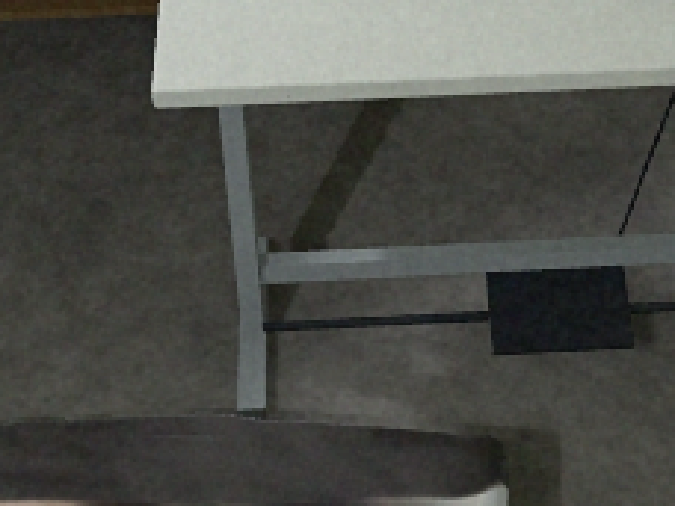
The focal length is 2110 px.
closer one (the point at (x=448, y=341), the point at (x=211, y=45))	point at (x=211, y=45)
measured distance the point at (x=333, y=418) to the point at (x=164, y=57) (cm)	79
depth at the point at (x=81, y=427) (cm)	349
the point at (x=433, y=389) camera depth (cm)	387
the point at (x=333, y=418) range from camera (cm)	382
